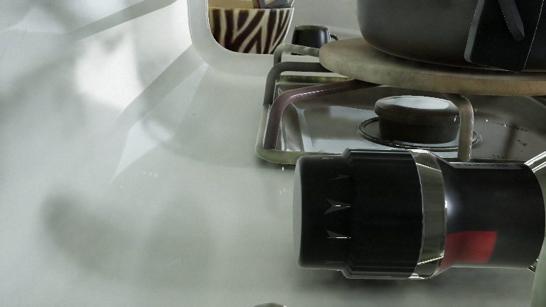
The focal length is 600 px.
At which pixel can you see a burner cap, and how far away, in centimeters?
[397,108], 40.0 centimeters

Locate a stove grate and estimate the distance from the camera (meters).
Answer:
(269, 123), 0.310 meters

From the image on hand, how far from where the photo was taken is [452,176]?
18.7cm

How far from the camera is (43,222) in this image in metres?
0.197

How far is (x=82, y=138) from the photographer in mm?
248

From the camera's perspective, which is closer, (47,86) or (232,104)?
(47,86)

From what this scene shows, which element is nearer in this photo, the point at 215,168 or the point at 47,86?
the point at 47,86

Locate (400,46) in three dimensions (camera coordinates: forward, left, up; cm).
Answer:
(34.2, -7.3, 6.1)

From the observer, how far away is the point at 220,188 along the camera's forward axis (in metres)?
0.282

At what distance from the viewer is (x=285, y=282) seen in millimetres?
202

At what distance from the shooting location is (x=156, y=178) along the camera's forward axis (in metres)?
0.281

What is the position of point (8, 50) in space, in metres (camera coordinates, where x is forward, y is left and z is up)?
(0.191, 0.085, 0.033)

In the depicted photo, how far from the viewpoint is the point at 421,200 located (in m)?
0.180

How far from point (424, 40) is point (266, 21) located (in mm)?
962

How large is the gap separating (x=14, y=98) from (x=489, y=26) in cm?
16.6

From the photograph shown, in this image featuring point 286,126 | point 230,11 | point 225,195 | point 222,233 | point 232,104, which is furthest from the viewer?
point 230,11

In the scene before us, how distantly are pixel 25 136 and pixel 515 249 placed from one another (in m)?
0.164

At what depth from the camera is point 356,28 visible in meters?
1.728

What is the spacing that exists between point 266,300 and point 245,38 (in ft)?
3.653
